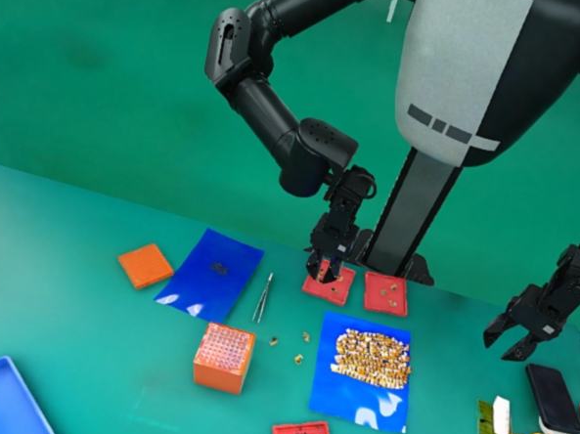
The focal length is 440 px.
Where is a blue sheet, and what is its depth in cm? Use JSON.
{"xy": [364, 396], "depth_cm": 85.5}
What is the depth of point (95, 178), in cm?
205.0
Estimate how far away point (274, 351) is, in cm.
87.6
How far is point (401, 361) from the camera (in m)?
0.916
